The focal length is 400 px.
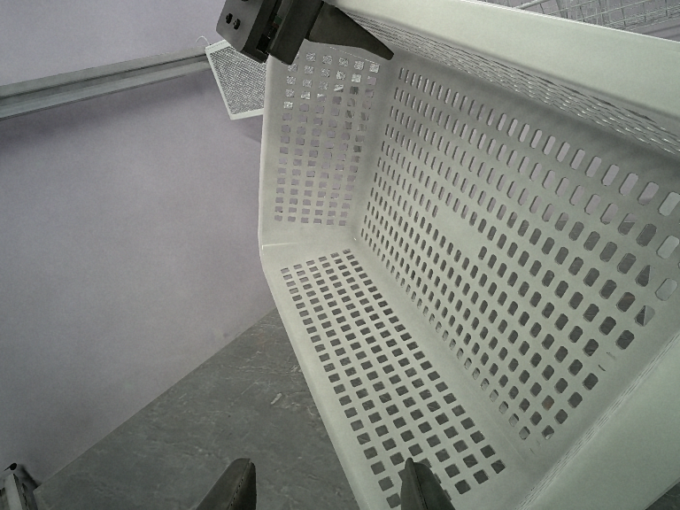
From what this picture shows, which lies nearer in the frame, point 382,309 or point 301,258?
point 382,309

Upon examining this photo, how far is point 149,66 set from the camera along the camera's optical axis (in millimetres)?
521

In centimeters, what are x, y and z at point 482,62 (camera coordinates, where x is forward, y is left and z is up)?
(16.5, -6.0, 8.0)

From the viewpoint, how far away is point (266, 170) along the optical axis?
0.38 m

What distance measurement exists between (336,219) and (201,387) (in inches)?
11.38

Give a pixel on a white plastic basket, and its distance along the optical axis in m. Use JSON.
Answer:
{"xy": [541, 62], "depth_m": 0.108}

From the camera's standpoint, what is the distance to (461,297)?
28.9cm

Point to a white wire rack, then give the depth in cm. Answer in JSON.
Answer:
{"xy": [559, 2], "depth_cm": 38.4}

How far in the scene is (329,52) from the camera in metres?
0.33

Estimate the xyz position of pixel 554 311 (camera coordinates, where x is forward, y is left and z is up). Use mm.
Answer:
(222, -120, -32)

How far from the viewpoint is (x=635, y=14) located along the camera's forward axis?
0.47m

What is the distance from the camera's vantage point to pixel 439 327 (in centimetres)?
32.5

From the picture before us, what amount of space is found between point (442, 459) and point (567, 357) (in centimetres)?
16.2

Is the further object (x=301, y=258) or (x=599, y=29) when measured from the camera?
(x=301, y=258)

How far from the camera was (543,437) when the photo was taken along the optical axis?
0.776ft

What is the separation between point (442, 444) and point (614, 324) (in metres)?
0.26

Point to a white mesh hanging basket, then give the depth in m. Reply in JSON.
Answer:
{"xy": [234, 117], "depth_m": 0.598}

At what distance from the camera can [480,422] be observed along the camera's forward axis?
273mm

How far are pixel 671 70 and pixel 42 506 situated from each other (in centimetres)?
58.7

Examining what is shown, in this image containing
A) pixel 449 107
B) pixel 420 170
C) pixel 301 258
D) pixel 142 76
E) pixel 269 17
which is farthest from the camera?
pixel 142 76
